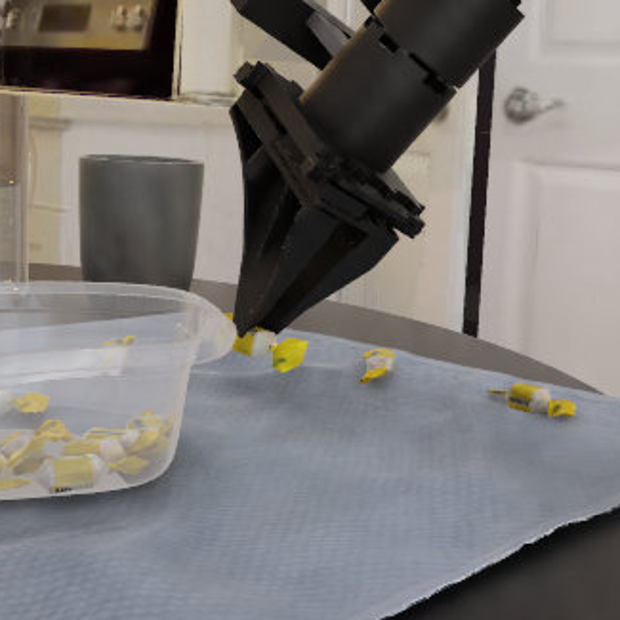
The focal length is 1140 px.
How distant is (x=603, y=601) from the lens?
0.357m

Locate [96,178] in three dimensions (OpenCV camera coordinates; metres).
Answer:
(-0.146, -0.091, 0.806)

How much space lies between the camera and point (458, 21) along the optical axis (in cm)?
51.9

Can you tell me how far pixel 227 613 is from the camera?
1.066 ft

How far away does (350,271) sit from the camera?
1.842 feet

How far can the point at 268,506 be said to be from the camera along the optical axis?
1.389ft

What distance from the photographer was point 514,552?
38.5 centimetres

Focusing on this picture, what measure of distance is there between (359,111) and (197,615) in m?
0.284

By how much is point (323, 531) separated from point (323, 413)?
0.523 ft

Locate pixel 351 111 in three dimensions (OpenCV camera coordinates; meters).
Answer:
(0.020, -0.094, 0.538)

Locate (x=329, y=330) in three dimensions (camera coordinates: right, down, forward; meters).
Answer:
(0.014, 0.014, 0.787)

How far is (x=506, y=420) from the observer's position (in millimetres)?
534

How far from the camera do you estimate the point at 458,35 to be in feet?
1.713

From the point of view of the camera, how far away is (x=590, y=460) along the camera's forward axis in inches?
19.20
